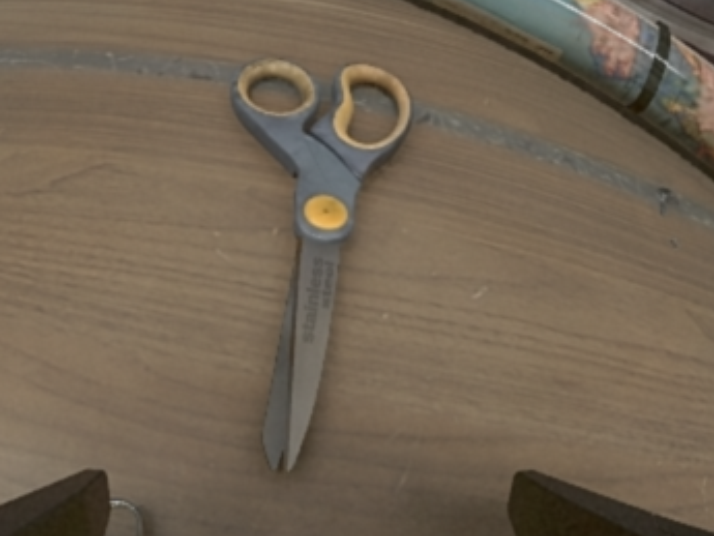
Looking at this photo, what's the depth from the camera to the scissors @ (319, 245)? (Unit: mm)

193

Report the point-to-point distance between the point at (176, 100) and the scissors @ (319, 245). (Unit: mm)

110

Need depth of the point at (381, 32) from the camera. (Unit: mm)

312

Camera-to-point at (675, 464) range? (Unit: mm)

188

